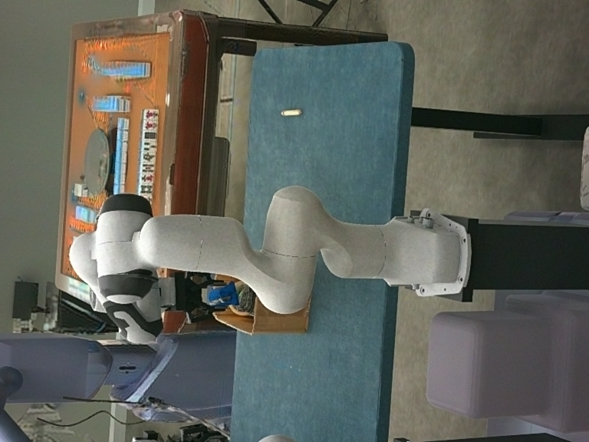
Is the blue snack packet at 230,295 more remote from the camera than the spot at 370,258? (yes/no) Yes.
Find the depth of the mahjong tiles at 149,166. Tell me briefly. 4.01 m or so.
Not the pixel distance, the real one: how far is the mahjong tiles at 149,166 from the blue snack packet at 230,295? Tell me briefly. Best guess: 1.04 m.
